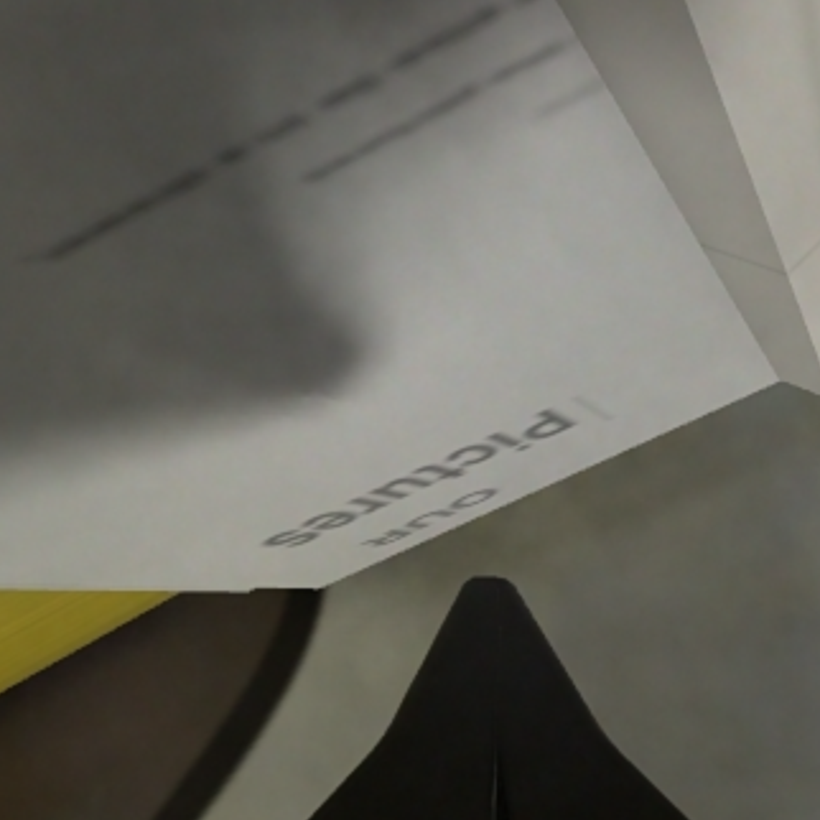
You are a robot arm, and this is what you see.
| hand lateral shift for pixel x=704, y=222 | 0.02 meters to the right |
| Tool tip up/down in camera frame to pixel x=704, y=222 | up |
| pixel x=704, y=171 vertical alignment error from the gripper's centerline, hand camera | 0.04 meters up |
| pixel x=704, y=171 left or right of hand | right |
